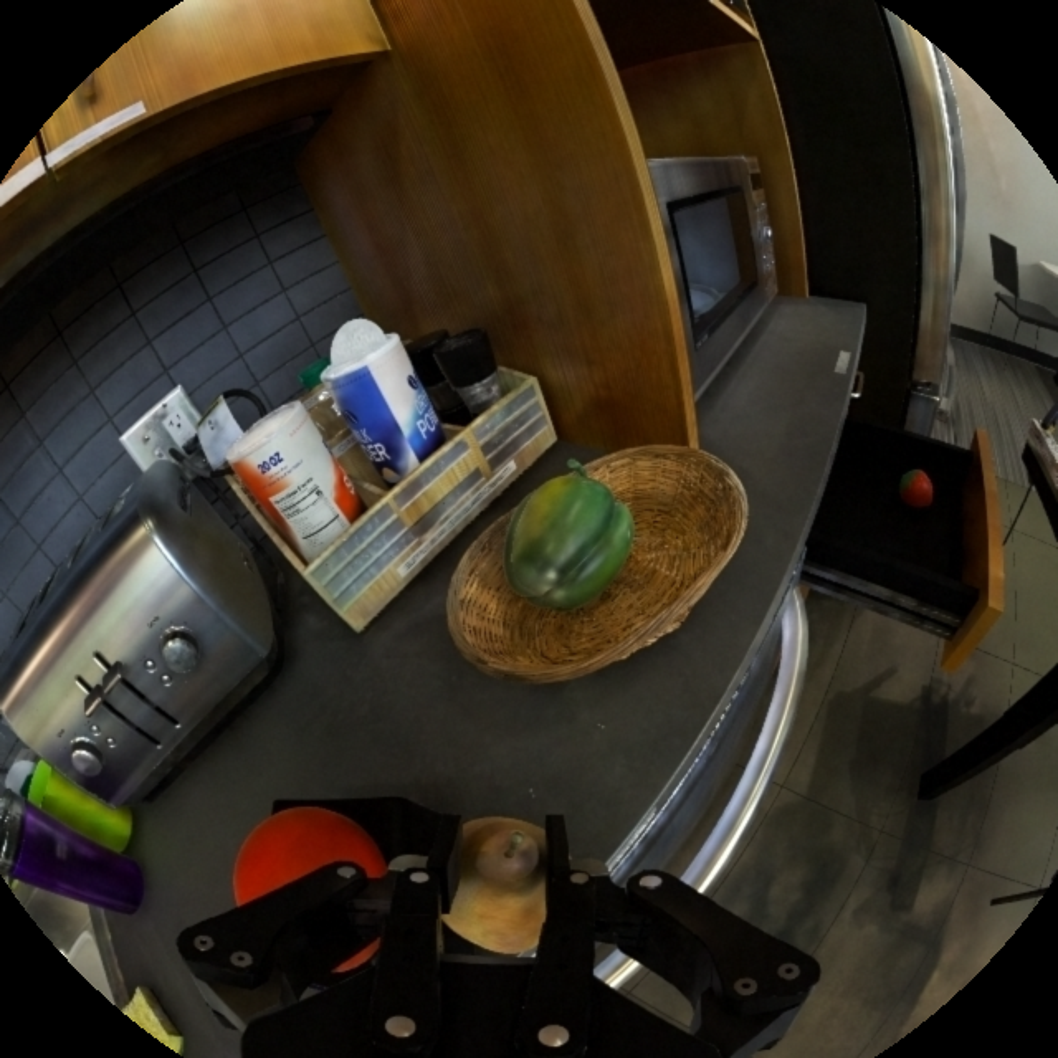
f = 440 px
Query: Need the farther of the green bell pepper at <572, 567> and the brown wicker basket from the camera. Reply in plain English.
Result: That would be the brown wicker basket.
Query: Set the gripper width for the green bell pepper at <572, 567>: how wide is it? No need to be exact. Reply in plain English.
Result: Probably around 9 centimeters.
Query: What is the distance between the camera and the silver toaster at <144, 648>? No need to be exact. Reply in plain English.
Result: Looks like 25 centimeters.
